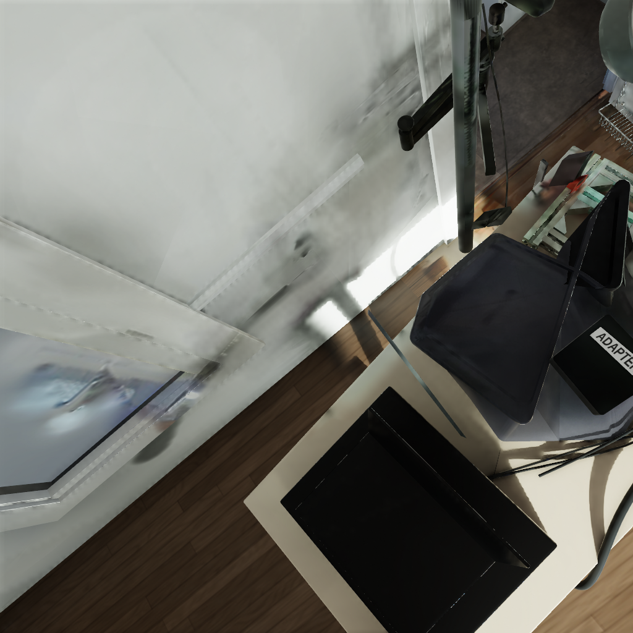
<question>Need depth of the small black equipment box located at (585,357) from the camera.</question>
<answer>87 centimeters</answer>
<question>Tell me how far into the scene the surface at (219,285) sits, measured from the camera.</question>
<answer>123 centimeters</answer>
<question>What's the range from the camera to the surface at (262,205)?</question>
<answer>111 centimeters</answer>
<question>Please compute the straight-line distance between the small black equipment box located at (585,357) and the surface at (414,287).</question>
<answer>118 centimeters</answer>
